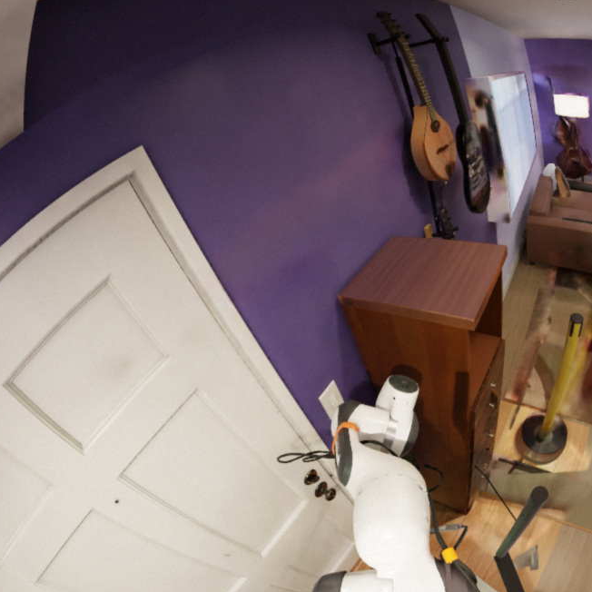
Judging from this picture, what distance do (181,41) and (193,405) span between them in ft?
2.695

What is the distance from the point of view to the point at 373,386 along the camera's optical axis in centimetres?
119.8

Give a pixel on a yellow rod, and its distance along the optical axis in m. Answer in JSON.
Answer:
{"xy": [546, 428], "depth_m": 1.520}

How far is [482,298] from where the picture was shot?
0.739 m

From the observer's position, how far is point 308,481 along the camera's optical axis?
3.261 feet

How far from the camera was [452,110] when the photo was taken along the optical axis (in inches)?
59.05

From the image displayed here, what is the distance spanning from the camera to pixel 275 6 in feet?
2.263

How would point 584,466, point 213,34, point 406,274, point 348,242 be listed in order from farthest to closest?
point 584,466 → point 348,242 → point 406,274 → point 213,34

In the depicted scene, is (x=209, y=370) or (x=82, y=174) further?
(x=209, y=370)

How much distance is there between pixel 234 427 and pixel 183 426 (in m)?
0.142

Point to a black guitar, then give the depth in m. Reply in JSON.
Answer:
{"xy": [478, 190], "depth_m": 1.288}

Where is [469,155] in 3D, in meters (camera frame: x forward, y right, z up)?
(1.196, 0.703, 0.620)

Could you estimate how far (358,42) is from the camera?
0.928 meters

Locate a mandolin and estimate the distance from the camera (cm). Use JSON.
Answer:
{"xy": [426, 127], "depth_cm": 104.3}

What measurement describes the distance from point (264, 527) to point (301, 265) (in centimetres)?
84.7

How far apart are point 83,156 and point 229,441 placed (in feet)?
2.402

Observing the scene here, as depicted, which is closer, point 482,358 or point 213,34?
point 213,34

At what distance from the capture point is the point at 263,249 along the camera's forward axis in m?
0.797

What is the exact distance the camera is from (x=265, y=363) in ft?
2.672

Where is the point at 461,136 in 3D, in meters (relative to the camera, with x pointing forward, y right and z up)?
(1.154, 0.649, 0.682)
